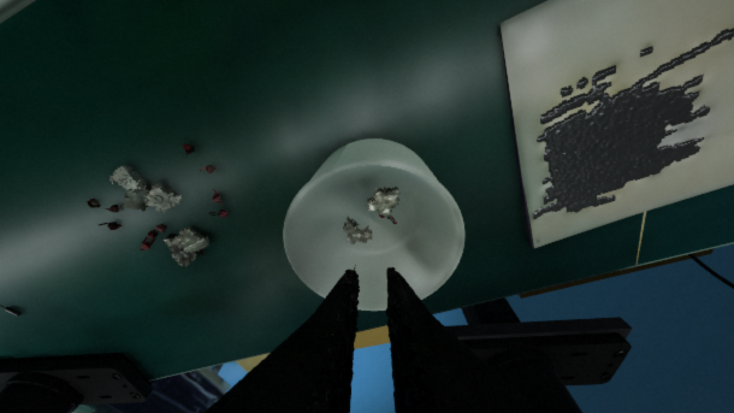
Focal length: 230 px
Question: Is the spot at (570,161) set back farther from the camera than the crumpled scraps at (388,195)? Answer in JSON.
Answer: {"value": true}

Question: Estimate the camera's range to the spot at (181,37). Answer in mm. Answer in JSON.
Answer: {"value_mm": 127}

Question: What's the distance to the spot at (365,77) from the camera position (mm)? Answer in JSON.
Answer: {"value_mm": 135}

